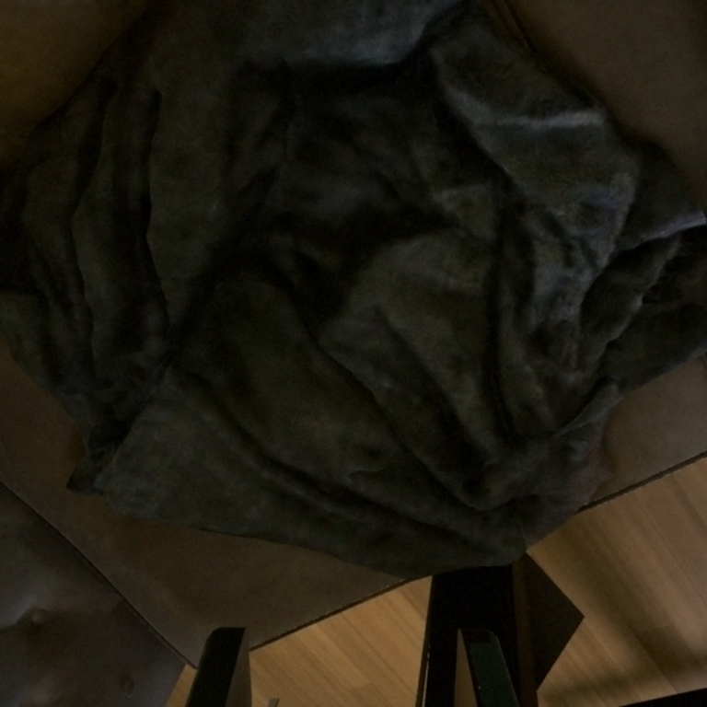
How far ahead of the fingertips, along the gripper's axis, is the point at (223,155) in cm? Digits only.
=> 32.3
Sideways distance, fingertips to the point at (567,253) in cm?
=> right: 16.9
Is the point at (376,362) rightward of where the gripper currently is? Reply YES or NO.
=> YES
pointing at the point at (223,155): required horizontal and vertical move
Use cm.
=> left: 9.3, then up: 13.9
Work out how far the point at (376,362) is from the camera's viewpoint. Use cm. Digits only.
=> 49.6
Vertically, in the tool's frame, how far is it from the tool tip's line to the point at (567,253) in cm?
=> up: 6.8
Forward distance along the tool axis, fingertips to the point at (567,253) in cm? Digits only.
=> 35.1
